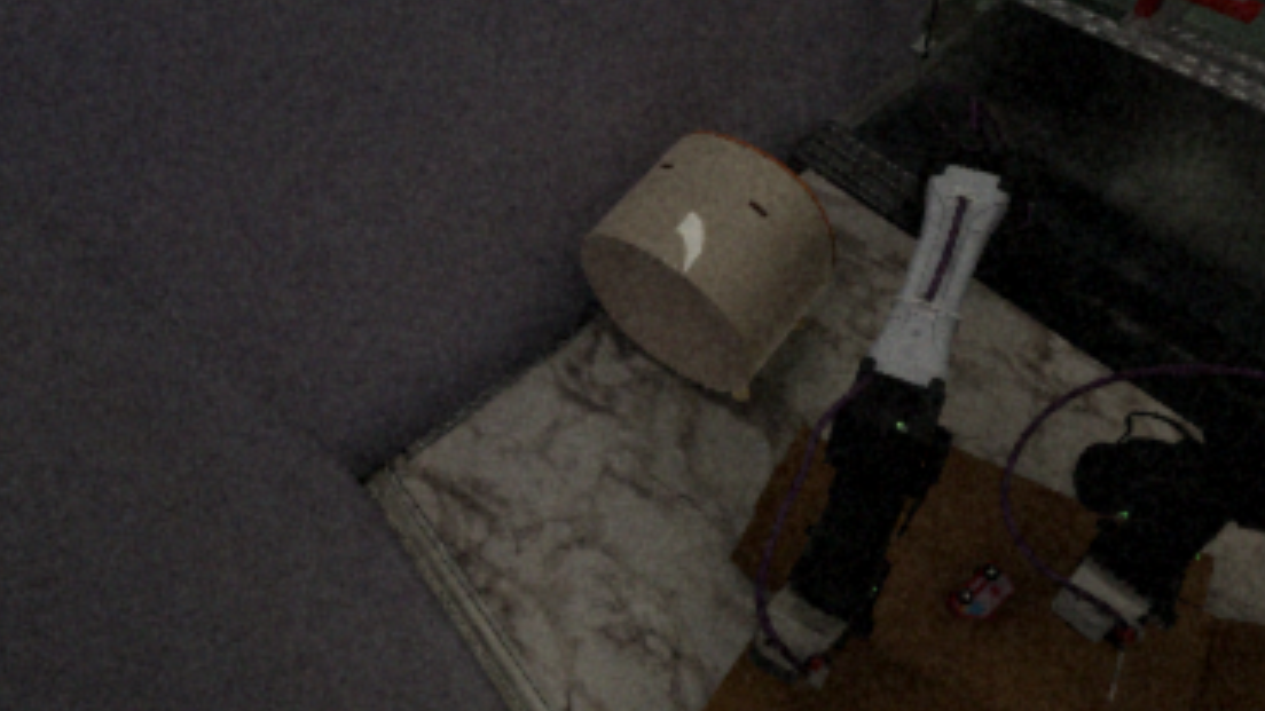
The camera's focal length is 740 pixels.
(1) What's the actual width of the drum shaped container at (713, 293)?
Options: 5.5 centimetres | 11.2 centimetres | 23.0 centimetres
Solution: 23.0 centimetres
